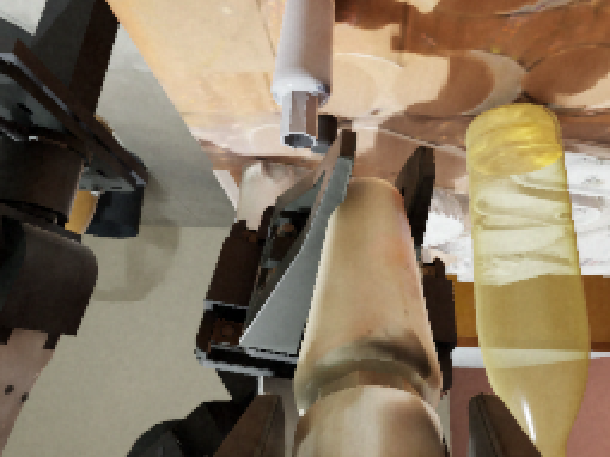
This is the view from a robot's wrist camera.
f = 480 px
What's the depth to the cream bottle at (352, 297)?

0.106 meters.

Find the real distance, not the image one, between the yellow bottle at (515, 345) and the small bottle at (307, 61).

0.198 meters.

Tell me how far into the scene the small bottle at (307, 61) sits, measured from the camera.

0.222 meters.

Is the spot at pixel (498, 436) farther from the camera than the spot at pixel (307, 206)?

No.

